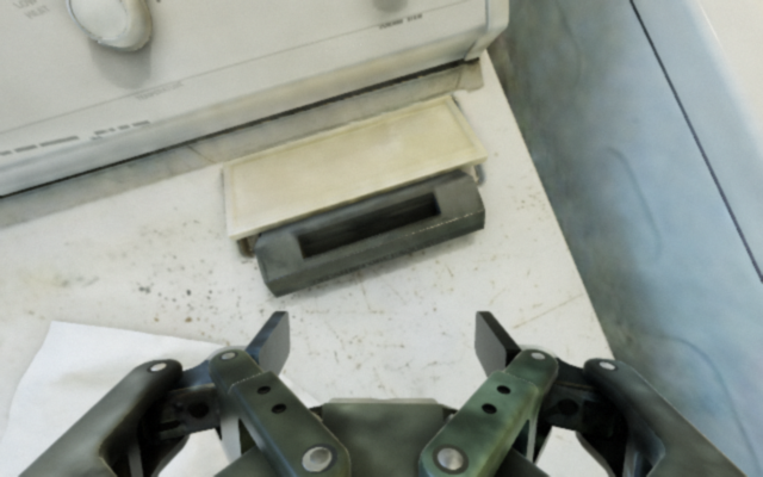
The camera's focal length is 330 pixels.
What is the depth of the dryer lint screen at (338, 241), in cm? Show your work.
Physical size ~ 17.8 cm
Edge pixels: (260, 268), (480, 194)
Apparent size = sqrt((480 - 260)**2 + (268 - 194)**2) = 232 px
Depth = focal length * physical size / apparent size = 330 * 17.8 / 232 = 25.3 cm
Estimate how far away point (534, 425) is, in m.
0.087
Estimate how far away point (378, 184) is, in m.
0.262
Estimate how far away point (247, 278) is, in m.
0.281
